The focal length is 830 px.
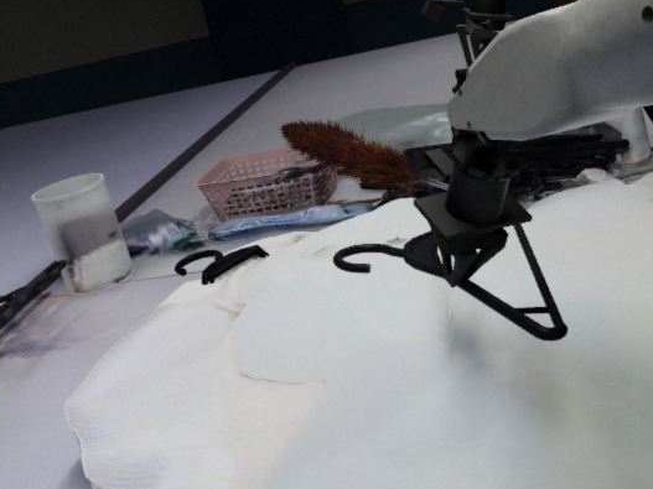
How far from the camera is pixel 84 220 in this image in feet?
5.373

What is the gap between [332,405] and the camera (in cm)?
84.8

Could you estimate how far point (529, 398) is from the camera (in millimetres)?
846

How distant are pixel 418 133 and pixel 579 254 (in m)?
1.087

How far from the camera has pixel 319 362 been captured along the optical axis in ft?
2.916

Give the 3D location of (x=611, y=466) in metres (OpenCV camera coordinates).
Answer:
(0.261, 0.203, 0.757)

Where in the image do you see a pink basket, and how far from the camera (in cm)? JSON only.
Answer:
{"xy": [203, 182], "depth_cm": 192.3}

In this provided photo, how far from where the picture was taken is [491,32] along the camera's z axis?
130.0cm

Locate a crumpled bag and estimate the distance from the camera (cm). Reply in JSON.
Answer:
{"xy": [161, 227], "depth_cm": 181.1}

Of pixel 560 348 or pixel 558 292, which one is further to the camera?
pixel 558 292

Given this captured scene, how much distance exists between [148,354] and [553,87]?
623 millimetres

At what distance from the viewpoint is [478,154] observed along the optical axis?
2.694ft

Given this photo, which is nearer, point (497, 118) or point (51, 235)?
point (497, 118)

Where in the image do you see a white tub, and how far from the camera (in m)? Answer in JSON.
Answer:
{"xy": [91, 239], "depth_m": 1.651}

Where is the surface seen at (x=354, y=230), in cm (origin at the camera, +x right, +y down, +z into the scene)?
(4.1, -1.9, 118.4)

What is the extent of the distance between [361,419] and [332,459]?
0.166 feet

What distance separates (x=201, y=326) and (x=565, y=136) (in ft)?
3.236

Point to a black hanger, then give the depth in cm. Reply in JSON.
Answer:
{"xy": [464, 285], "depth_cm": 88.8}

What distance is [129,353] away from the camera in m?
1.055

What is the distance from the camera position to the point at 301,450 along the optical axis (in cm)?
82.8

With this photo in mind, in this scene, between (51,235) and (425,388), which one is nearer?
(425,388)
